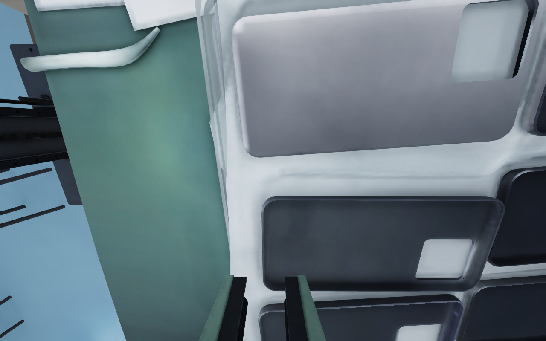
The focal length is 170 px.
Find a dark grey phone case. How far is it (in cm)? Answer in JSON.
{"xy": [345, 257], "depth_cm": 13.6}
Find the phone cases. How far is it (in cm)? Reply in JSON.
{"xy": [384, 70], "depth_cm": 9.9}
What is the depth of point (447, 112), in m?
0.105
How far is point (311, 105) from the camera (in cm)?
10.5
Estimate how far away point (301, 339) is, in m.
0.071
